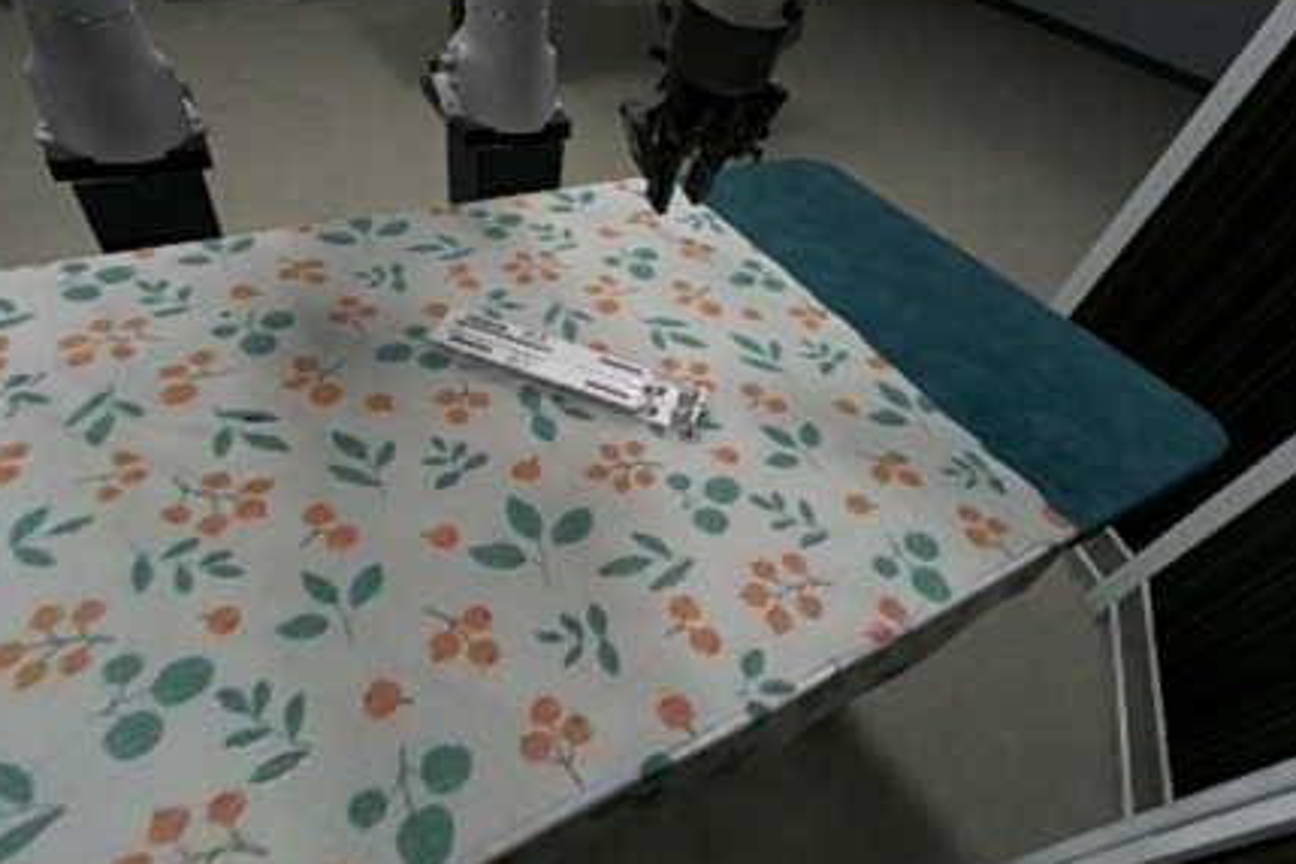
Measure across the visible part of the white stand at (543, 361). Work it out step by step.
Physical size ~ 27.1 cm
Endpoints: (438, 326), (697, 412)
Apparent size = sqrt((697 - 438)**2 + (412 - 326)**2) = 273 px
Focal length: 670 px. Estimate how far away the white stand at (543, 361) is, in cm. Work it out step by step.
Distance = focal length * physical size / apparent size = 670 * 27.1 / 273 = 66.5 cm
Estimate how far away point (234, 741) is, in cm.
41.6
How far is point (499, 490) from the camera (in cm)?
57.0
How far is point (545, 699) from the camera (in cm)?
45.8
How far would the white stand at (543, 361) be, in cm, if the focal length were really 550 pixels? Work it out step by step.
Distance = focal length * physical size / apparent size = 550 * 27.1 / 273 = 54.6 cm
